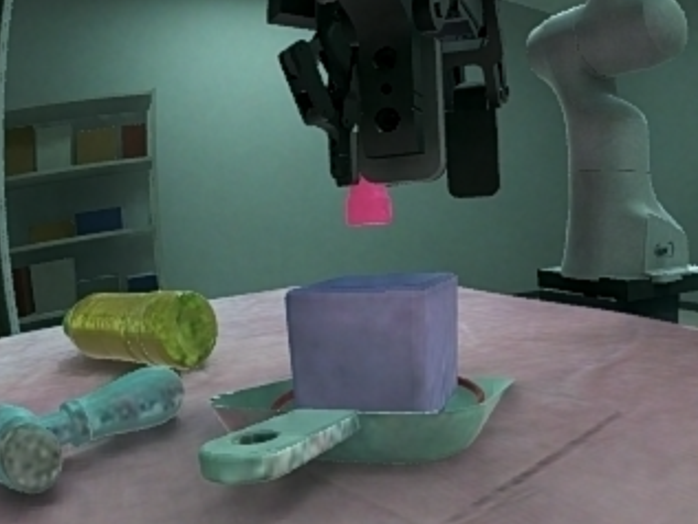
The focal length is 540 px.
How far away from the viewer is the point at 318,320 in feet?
0.82

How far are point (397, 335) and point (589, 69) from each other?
1.911 ft

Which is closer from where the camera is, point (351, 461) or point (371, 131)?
point (371, 131)

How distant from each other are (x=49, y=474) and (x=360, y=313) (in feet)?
0.53

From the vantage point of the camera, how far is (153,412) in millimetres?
275

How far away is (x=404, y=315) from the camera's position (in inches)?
9.10

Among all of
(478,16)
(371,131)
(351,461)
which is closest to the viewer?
(371,131)

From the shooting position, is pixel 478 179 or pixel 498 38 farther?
pixel 478 179

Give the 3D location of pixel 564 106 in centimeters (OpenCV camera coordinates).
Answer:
(27.6, -21.7, 66.3)

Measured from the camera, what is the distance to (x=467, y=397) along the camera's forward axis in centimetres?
28.1

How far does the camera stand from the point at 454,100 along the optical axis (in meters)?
0.22

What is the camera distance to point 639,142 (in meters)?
0.60

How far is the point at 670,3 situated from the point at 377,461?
0.63m

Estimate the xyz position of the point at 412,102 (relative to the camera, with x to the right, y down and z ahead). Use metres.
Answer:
(0.014, -0.039, 0.127)

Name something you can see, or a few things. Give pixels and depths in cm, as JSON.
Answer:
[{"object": "turquoise toy hammer", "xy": [115, 410], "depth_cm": 26.0}, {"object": "bottle", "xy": [164, 329], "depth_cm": 39.1}, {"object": "green dustpan", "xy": [443, 432], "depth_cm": 20.5}]

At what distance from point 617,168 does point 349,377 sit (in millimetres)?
518

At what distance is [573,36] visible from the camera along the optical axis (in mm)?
627

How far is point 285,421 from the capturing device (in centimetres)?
19.1
